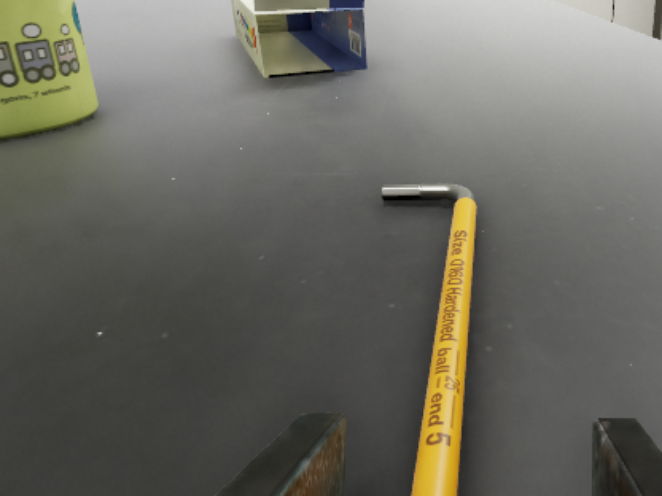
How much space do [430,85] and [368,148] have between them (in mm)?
126

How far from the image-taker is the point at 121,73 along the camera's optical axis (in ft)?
1.509

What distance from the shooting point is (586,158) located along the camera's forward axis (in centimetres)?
24.2

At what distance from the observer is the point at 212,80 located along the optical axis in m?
0.426

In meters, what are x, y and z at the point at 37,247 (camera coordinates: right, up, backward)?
(-0.085, 0.003, -0.222)

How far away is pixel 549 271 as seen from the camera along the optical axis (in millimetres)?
168

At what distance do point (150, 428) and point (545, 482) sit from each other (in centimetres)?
7.8

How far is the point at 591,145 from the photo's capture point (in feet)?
0.838

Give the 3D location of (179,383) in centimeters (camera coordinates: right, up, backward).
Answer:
(-2.9, -2.8, -15.1)

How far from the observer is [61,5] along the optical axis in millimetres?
328

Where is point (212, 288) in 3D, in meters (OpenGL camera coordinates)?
(-0.029, -0.009, -0.185)

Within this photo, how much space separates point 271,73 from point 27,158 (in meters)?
0.172

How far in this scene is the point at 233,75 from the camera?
0.437 meters

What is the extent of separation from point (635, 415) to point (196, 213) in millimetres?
163

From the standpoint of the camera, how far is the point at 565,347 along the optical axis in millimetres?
138

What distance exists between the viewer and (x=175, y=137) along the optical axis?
31.6 centimetres
